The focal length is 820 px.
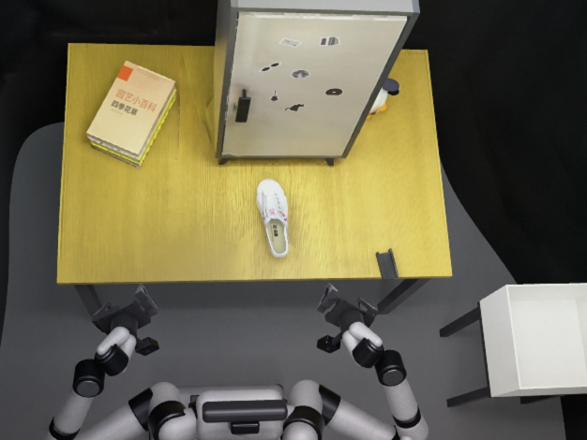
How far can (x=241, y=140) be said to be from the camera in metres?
2.336

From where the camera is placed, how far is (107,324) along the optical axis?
71.59 inches

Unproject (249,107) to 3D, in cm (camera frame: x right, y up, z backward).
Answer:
(-11.3, 29.3, -213.0)

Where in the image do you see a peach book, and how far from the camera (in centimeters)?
[148,99], 248.5 centimeters

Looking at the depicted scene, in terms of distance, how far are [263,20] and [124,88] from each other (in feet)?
2.885

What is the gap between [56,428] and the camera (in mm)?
1782

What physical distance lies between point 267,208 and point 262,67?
2.054 feet

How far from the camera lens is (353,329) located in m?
1.833

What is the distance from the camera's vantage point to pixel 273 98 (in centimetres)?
209.2

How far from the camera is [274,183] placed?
2540mm

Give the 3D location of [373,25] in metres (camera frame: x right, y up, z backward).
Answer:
(0.173, 0.421, -1.777)

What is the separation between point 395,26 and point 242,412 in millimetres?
888

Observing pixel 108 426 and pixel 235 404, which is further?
pixel 108 426

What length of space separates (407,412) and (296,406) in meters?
0.254

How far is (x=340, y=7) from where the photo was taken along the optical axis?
171.3cm

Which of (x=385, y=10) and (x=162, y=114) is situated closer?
(x=385, y=10)

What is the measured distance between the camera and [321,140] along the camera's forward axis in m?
2.368

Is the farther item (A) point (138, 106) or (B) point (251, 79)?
(A) point (138, 106)

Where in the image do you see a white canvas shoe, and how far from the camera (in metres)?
(278, 225), 2.517 metres
